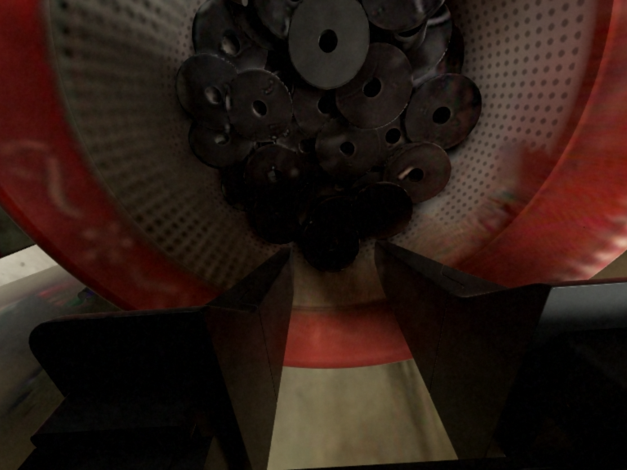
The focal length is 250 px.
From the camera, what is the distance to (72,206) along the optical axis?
7.9cm

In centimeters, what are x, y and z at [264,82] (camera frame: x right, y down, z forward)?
(-2.2, -6.6, 10.9)

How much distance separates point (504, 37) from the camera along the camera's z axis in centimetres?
9.0

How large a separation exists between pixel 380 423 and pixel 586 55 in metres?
0.243

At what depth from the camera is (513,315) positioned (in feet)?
0.144

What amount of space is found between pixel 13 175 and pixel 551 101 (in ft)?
0.531

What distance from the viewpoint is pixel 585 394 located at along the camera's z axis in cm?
3.7

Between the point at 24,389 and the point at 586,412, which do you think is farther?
the point at 24,389

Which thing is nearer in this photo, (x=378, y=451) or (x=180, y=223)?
(x=180, y=223)

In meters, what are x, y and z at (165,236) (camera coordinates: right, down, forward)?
(-0.061, 0.001, 0.103)

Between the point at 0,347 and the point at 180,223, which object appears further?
the point at 0,347

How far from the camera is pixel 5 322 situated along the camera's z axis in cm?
73.1

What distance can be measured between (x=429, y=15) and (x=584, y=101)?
5.4 centimetres

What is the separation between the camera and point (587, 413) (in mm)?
37

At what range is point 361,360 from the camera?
0.347 feet

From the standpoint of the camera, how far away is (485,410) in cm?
5.3

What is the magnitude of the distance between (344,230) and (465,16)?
98mm
